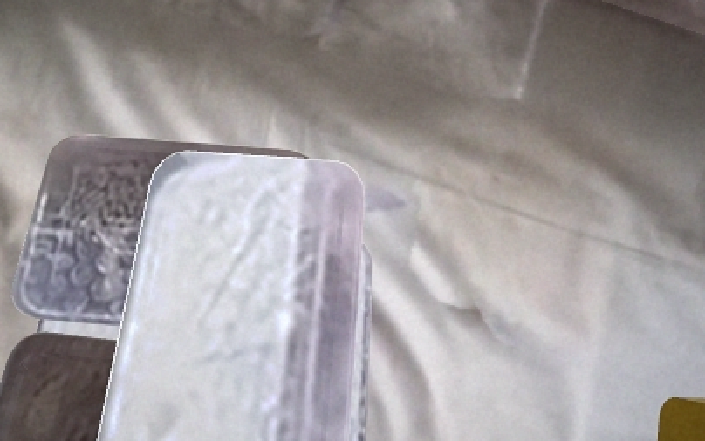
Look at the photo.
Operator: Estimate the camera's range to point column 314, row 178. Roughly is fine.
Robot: 20 centimetres
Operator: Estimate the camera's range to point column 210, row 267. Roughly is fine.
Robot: 19 centimetres
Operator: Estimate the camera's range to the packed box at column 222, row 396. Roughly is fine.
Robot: 18 centimetres
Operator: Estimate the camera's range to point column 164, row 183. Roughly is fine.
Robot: 20 centimetres
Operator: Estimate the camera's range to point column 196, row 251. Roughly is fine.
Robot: 19 centimetres
